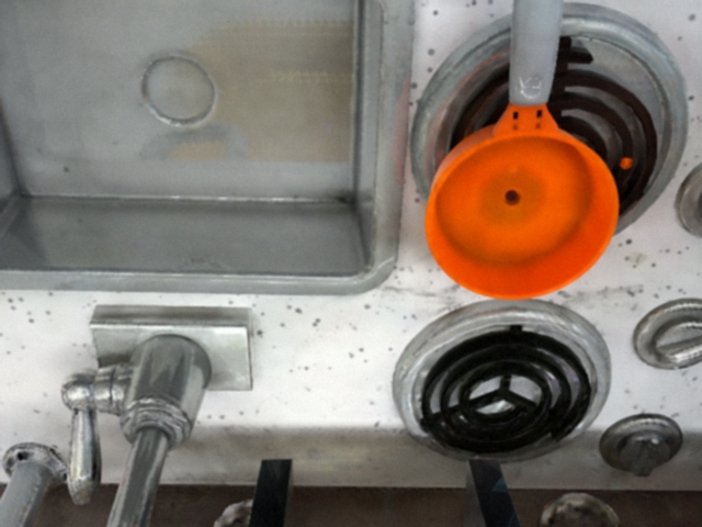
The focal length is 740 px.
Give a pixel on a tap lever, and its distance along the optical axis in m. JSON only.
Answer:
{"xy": [85, 466], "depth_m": 0.405}

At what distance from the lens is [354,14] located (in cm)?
40.4

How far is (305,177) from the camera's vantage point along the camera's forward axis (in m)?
0.460

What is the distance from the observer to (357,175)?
0.456 meters

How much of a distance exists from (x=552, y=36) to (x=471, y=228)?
0.111 m

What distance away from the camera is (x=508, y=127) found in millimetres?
321

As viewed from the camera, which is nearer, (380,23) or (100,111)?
(380,23)

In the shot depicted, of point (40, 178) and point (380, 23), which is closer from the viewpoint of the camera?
point (380, 23)

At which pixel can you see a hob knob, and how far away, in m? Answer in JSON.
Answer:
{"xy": [681, 347], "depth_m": 0.431}

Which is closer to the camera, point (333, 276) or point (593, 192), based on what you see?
point (593, 192)

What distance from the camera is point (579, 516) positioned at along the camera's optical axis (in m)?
0.441

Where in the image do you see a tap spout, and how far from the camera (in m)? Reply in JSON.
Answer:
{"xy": [133, 513], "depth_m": 0.340}

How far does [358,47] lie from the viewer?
0.413 m

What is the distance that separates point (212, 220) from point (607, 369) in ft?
0.838

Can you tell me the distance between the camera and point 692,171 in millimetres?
382

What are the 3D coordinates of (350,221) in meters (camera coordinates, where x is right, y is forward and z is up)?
(0.000, 0.456, 0.026)

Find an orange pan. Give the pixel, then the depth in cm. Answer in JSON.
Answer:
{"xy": [541, 200], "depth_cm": 36.8}

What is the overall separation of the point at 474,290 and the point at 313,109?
0.149 meters

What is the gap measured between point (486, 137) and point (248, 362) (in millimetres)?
197

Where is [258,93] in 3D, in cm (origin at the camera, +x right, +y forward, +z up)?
(-5.3, 42.9, 9.8)

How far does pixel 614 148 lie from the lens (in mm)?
369
